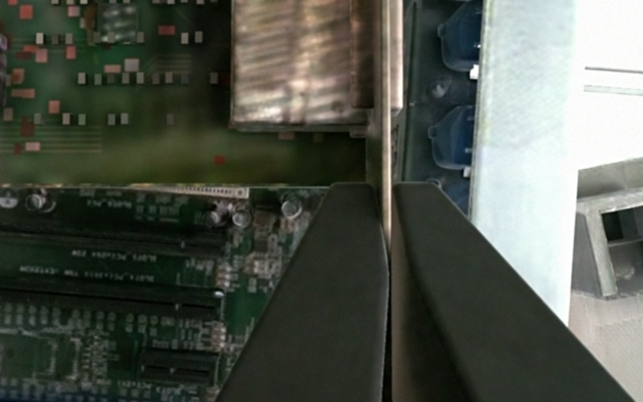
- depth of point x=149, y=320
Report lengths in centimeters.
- Close to 27.6 cm.
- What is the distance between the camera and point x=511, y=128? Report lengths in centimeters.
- It's roughly 12.9 cm from the lens.
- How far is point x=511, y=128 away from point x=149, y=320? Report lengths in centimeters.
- 17.7 cm or so.
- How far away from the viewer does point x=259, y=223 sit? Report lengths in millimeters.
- Roughly 274 mm from the viewpoint.
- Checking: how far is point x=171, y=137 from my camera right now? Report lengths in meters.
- 0.086 m.
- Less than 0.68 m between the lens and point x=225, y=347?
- yes
